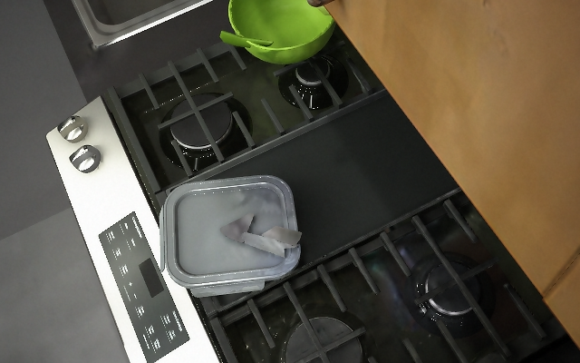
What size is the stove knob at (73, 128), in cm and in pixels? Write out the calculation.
Real size: about 5.0 cm
Opposite edges: (63, 137), (85, 120)
Size in pixels = sqrt((85 - 63)^2 + (137 - 120)^2) = 28 px
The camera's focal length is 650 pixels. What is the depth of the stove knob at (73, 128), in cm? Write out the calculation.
Depth = focal length * real size / size in pixels = 650 * 5.0 / 28 = 116.1 cm
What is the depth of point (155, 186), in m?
1.081
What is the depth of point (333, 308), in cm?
102.9
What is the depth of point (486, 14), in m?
0.419
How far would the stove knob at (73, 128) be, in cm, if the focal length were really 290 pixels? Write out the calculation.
Depth = focal length * real size / size in pixels = 290 * 5.0 / 28 = 51.8 cm
